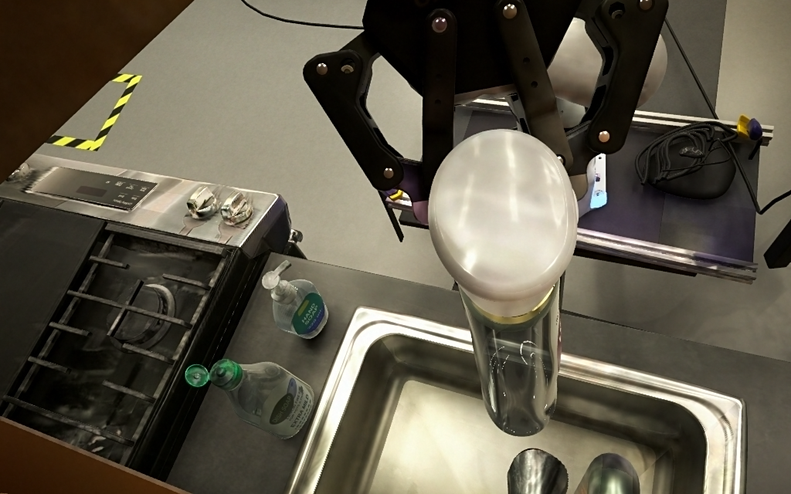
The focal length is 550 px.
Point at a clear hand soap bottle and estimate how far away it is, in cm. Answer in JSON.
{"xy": [305, 304], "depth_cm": 80.1}
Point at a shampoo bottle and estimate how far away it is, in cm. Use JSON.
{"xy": [479, 221], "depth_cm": 18.1}
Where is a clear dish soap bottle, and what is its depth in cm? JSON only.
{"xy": [269, 411], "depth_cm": 69.6}
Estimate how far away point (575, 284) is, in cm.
171.7
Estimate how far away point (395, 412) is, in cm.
90.8
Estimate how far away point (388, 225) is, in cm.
197.4
